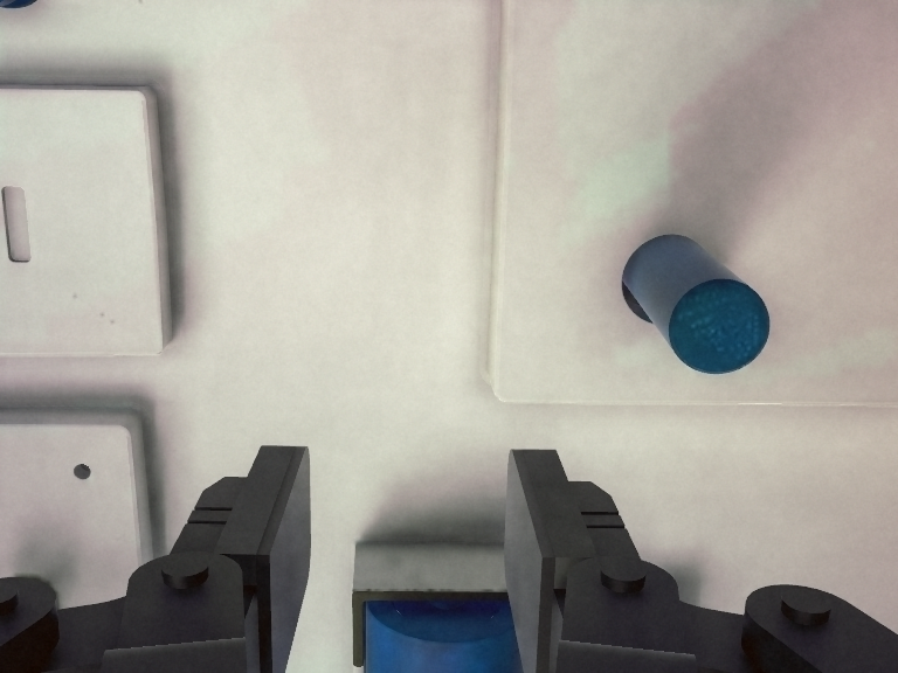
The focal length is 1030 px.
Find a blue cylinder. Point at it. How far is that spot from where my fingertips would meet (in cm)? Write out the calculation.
Where the fingertips would meet: pixel (408, 524), depth ≈ 15.2 cm
Blue cylinder: pixel (737, 317), depth ≈ 15.9 cm
Forward = object depth - fingertip depth = 15.9 - 15.2 = 0.7 cm
Right of the fingertips ≈ 5.1 cm
Down from the fingertips ≈ -3.1 cm
Distance = √(forward² + right² + down²) = √(0.7² + 5.1² + (-3.1)²) = 6.0 cm
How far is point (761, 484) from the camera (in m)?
0.221
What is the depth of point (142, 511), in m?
0.212
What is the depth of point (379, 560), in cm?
21.5
